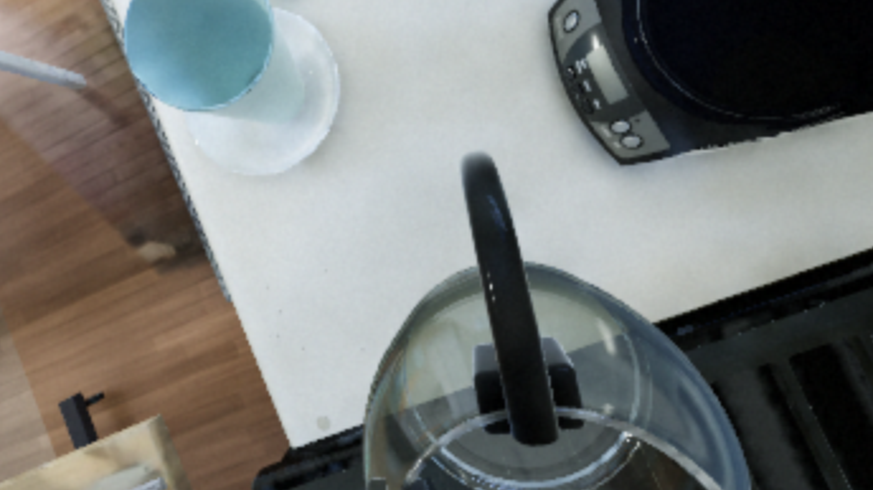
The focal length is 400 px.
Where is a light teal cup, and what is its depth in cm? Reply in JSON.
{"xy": [237, 36], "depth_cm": 30.1}
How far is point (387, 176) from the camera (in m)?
0.346
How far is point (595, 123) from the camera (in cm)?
30.1
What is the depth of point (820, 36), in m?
0.254
